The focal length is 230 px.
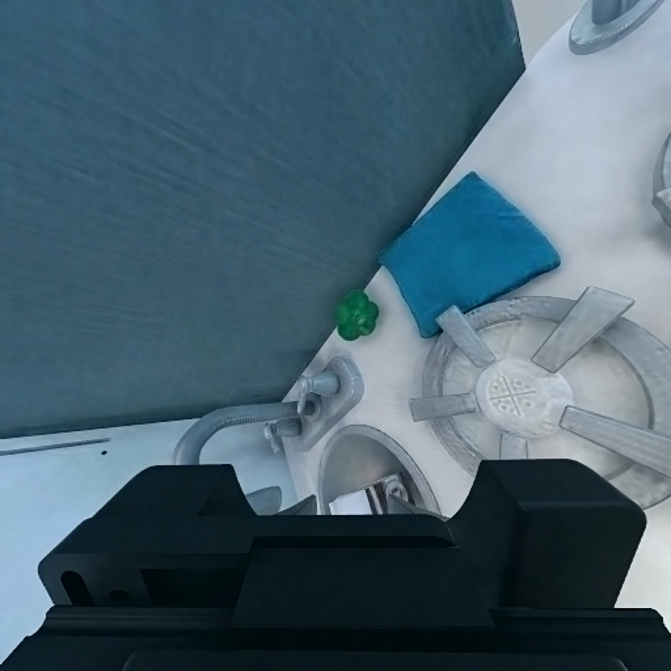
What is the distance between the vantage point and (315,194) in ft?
0.572

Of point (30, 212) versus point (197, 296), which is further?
point (197, 296)

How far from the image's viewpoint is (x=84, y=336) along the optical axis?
180 mm

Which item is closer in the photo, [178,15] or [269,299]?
[178,15]

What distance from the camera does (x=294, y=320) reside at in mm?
261

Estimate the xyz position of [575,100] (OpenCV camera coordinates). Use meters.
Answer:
(0.154, -0.151, 0.146)

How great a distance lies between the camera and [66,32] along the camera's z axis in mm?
92

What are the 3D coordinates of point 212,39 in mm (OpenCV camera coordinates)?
(-58, -140, 107)

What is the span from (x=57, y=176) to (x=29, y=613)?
0.296m

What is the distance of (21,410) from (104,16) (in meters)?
0.294

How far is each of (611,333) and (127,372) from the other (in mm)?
362

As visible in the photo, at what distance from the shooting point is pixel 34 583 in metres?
0.173

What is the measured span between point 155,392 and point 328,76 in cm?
31.5

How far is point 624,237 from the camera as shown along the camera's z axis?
12.4 centimetres

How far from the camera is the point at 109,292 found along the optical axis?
0.165 m

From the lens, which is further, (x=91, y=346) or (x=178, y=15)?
(x=91, y=346)

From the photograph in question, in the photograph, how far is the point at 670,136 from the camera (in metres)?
0.111
